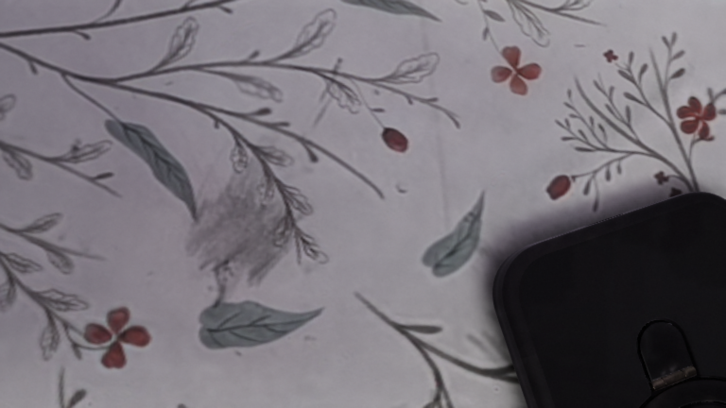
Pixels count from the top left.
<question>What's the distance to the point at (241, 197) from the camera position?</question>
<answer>20.4 centimeters.</answer>
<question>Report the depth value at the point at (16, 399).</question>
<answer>18.9 centimeters.</answer>
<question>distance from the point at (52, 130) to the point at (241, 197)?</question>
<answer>5.2 centimeters.</answer>
